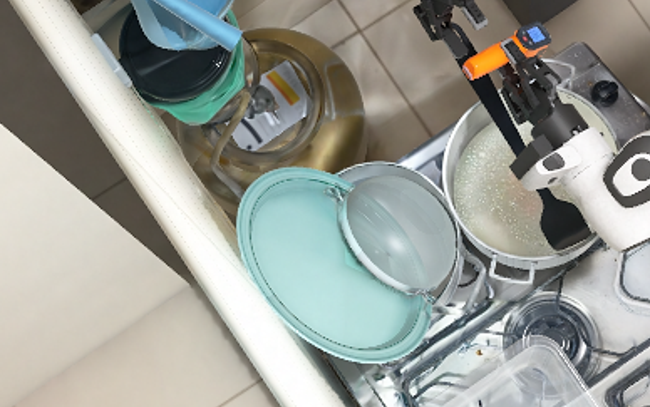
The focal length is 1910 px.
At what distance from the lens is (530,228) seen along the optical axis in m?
3.064

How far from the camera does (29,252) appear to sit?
10.126 ft

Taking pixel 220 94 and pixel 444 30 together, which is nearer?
pixel 444 30

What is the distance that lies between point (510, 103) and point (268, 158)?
0.923m

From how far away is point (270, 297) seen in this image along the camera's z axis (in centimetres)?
274.1

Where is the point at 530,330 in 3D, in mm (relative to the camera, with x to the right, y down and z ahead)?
(330, 205, 3076)

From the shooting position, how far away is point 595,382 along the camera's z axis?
3.060 m

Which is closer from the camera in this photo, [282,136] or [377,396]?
[377,396]

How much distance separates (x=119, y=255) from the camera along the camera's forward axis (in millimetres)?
3464

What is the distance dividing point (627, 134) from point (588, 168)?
483 mm

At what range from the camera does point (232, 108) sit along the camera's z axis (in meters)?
3.588

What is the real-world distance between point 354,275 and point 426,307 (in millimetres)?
124

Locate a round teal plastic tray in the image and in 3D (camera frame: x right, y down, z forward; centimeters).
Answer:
[302, 225], at (-3.4, 3.3, 288.7)

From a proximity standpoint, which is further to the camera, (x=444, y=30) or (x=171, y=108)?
(x=171, y=108)

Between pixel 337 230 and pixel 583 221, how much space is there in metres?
0.410

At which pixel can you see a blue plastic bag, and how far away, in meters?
[171,19], 2.890 meters

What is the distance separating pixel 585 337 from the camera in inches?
120.09

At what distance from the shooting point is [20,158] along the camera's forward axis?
104.28 inches

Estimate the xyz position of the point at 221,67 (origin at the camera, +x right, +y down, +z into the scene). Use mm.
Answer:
(-181, -239, 3373)

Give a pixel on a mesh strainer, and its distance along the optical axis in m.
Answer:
(402, 220), 2.894 m
